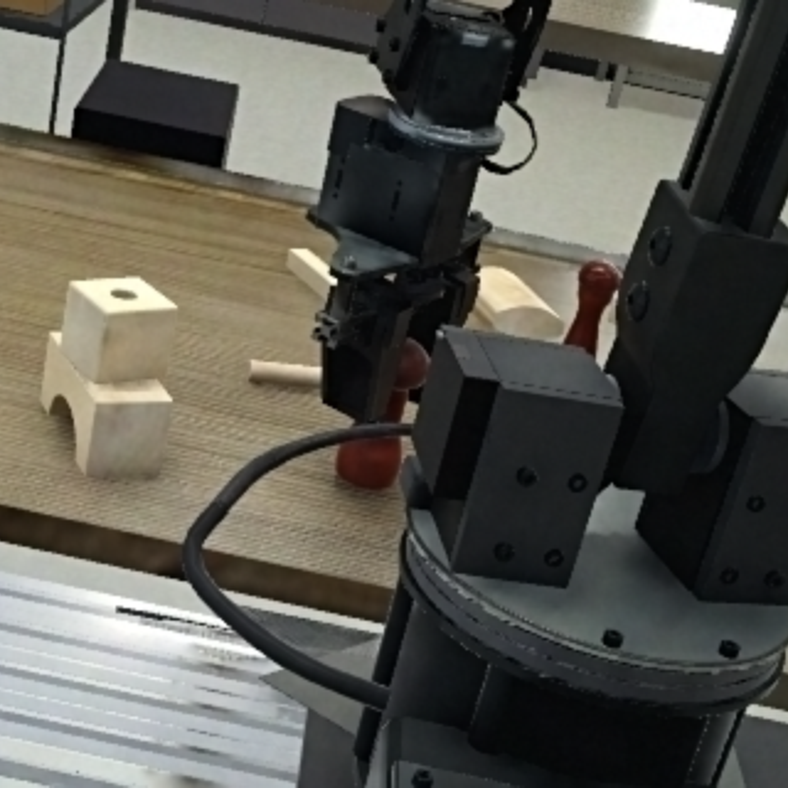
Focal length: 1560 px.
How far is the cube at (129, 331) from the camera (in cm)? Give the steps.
Physical span ~ 4.1 cm
Edges: (61, 331), (174, 331)
Span in the image = 174 - 61 = 113 px
Distance = focal length * physical span / span in the image = 1560 * 4.1 / 113 = 56.6 cm
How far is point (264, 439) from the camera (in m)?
0.607
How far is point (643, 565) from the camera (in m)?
0.376
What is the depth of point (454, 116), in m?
0.520
